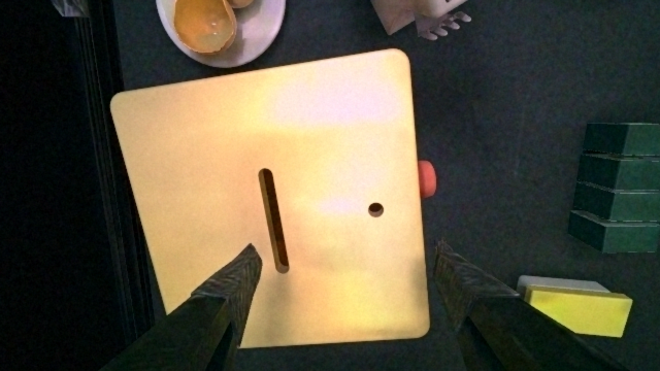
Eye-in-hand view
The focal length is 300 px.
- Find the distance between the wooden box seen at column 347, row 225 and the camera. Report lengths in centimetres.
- 15.5 centimetres
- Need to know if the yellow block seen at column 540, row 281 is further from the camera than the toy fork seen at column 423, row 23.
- yes
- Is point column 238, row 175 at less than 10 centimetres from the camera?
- no
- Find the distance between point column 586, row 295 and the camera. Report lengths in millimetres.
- 234 millimetres
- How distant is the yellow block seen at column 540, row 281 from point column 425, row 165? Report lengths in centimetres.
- 16.1 centimetres
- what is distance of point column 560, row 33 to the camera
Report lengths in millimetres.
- 224 millimetres
